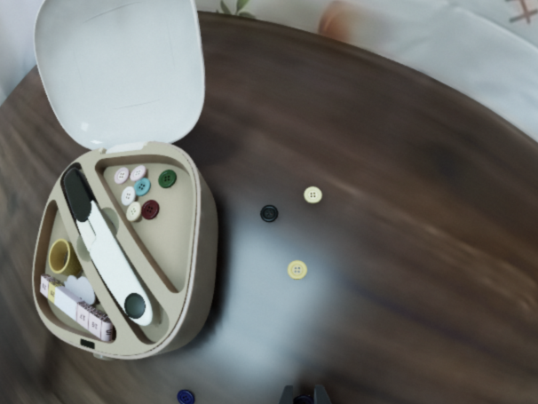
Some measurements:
[request] Self-check: in my camera frame, up or down to aim at the white thread snips at column 112, row 266? Answer in a sentence.
[reply] From the wrist cam's viewpoint, getting the tool on the white thread snips at column 112, row 266 means going up.
[request] Is the folded tape measure inside 8 inches of the manipulator's finger tips? Answer yes or no.
[reply] yes
[request] The white scalloped disc vs. the yellow ring thimble — which is nearer the gripper? Answer in a sentence.
[reply] When the white scalloped disc and the yellow ring thimble are compared by distance to the fingertips, the closer is the white scalloped disc.
